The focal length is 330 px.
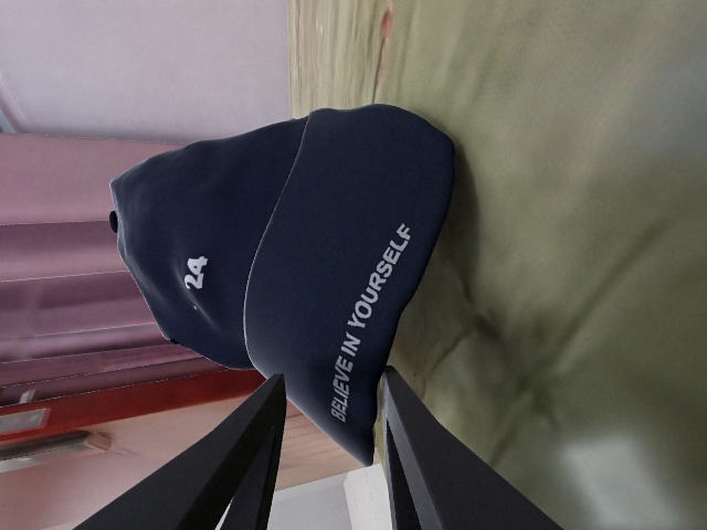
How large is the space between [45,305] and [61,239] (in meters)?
0.162

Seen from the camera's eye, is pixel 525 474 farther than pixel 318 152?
No

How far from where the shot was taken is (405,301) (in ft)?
0.295

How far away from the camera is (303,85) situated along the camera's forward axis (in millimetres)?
433

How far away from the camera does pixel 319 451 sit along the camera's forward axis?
0.991 meters

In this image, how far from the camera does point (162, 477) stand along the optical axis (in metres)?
0.053

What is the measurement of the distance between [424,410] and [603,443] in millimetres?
42

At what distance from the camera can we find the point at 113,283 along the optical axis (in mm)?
600

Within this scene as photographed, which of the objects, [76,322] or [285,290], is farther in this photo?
[76,322]

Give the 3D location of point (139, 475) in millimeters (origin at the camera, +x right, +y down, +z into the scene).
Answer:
(-465, 458, 708)

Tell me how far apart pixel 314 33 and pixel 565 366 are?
0.373 meters

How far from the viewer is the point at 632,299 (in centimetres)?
6.4

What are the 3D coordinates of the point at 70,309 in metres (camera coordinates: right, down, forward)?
(-0.492, 0.078, 0.565)

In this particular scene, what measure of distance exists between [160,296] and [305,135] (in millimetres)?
119

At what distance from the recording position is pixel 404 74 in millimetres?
148

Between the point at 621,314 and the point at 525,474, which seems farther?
the point at 525,474

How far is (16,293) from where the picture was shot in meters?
0.565
